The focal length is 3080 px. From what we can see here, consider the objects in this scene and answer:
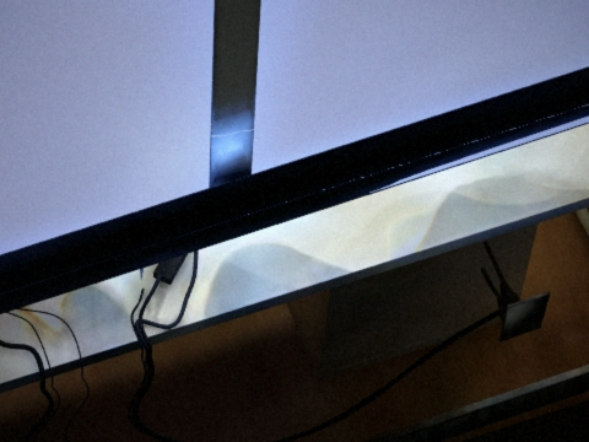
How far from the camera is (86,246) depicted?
407.0cm

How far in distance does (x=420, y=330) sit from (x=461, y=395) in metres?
0.138

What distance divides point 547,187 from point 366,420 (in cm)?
77.1

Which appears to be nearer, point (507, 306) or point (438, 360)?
point (507, 306)

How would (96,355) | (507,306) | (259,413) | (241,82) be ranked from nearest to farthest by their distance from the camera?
1. (241,82)
2. (96,355)
3. (507,306)
4. (259,413)

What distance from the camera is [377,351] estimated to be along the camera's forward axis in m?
5.178

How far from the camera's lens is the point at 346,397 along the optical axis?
17.056ft

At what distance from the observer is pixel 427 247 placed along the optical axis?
4509 millimetres

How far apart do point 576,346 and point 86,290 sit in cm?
112.5

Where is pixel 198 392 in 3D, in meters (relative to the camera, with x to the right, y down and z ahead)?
(-0.163, 0.289, 5.193)

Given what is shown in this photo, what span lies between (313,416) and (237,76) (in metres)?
1.454

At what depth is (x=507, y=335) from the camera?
488.1 cm

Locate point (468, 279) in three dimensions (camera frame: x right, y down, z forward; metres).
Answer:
(0.285, 0.096, 5.057)

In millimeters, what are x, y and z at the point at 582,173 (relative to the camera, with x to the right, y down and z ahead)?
(428, -70, 4576)

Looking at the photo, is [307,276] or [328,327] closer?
[307,276]

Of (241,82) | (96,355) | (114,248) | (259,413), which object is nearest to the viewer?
(241,82)

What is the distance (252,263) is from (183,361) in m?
0.763

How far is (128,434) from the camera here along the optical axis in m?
5.153

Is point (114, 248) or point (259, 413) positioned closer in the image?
point (114, 248)

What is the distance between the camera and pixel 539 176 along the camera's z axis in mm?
4571

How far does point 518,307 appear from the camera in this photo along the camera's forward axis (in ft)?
15.737

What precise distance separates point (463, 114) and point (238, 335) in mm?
1192

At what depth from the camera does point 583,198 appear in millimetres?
4557
